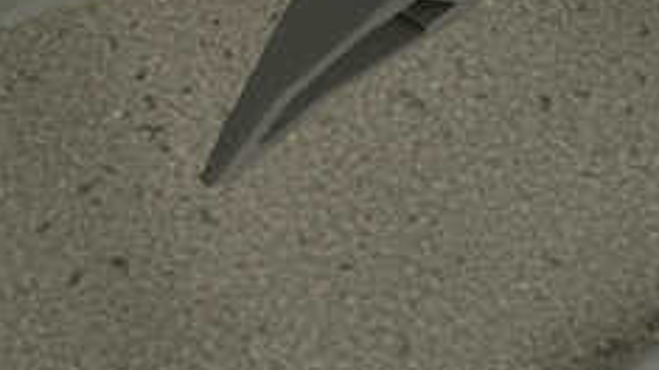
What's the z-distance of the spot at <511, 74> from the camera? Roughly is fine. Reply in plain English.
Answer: The distance between the lens and the spot at <511, 74> is 4 feet.
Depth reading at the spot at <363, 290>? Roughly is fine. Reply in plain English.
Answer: The distance from the camera to the spot at <363, 290> is 4 feet.
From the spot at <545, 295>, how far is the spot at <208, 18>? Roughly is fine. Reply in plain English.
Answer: Straight-line distance, the spot at <545, 295> to the spot at <208, 18>: 1 foot.
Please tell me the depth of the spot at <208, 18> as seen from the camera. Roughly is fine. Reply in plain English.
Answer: In camera coordinates, the spot at <208, 18> has a depth of 4 feet.
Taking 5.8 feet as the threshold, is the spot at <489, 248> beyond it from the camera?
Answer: No
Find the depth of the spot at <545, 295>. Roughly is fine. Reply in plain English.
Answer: The spot at <545, 295> is at a depth of 4 feet.
